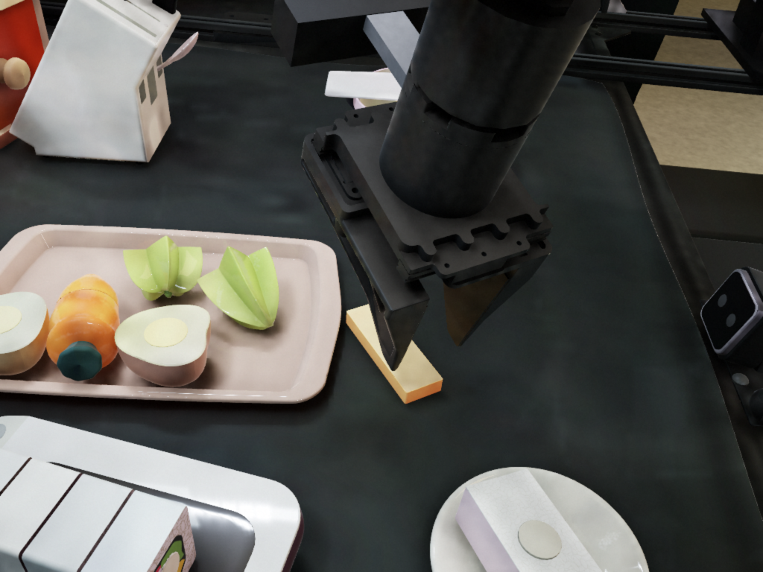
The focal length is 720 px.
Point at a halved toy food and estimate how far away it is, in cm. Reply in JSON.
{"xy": [173, 345], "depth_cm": 38.1}
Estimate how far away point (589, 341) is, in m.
0.45
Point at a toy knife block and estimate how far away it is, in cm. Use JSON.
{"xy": [112, 109], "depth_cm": 54.7}
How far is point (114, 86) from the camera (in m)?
0.54
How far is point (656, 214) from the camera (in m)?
0.58
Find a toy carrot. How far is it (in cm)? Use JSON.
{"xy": [71, 334], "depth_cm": 37.9}
